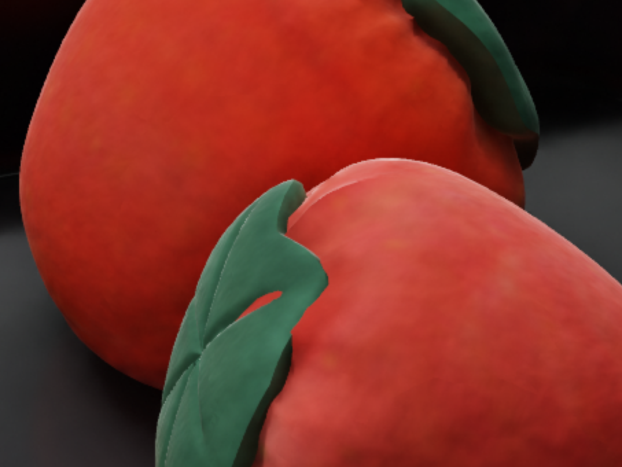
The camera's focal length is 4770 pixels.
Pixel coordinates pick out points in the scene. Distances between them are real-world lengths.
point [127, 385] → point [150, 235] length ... 2.8 cm
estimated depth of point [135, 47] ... 50.6 cm
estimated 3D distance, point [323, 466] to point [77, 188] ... 6.7 cm
